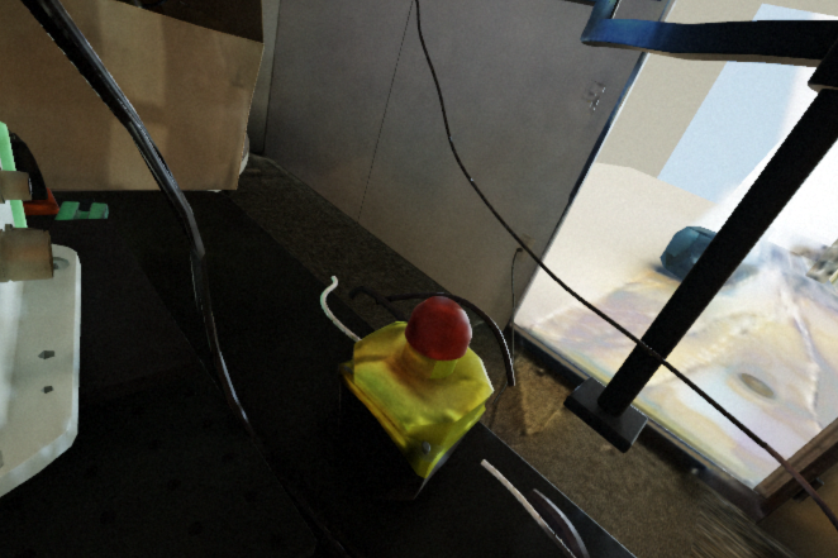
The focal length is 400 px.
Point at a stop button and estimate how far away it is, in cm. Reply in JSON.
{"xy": [400, 399], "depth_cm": 20.5}
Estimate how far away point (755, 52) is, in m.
0.271
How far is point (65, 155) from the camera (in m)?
0.557
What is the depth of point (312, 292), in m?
0.377
